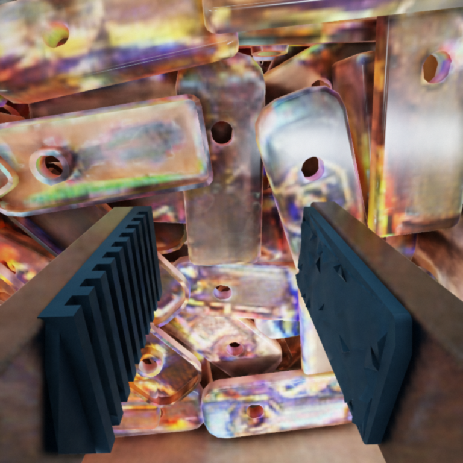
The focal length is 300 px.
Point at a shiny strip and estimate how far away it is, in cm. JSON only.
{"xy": [298, 399], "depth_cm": 11.1}
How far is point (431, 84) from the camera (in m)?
0.07
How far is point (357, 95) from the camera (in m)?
0.08
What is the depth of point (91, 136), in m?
0.08
